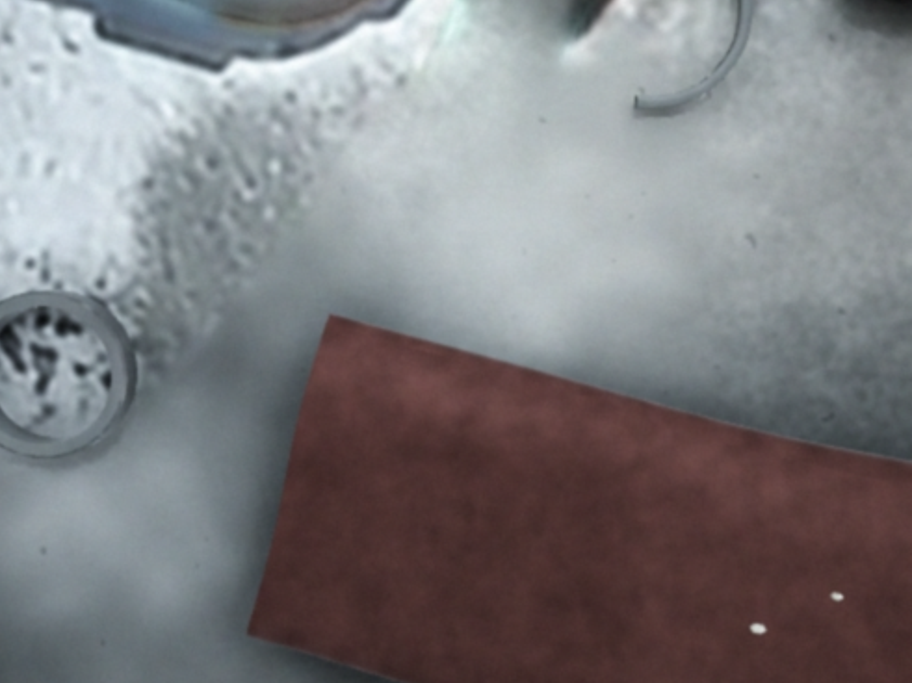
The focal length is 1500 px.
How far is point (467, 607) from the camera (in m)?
0.181
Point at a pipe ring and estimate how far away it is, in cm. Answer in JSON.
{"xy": [116, 333], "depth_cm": 19.4}
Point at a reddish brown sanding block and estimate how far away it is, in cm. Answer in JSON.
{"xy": [758, 583], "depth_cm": 17.8}
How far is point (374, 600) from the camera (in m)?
0.181
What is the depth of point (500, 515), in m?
0.180
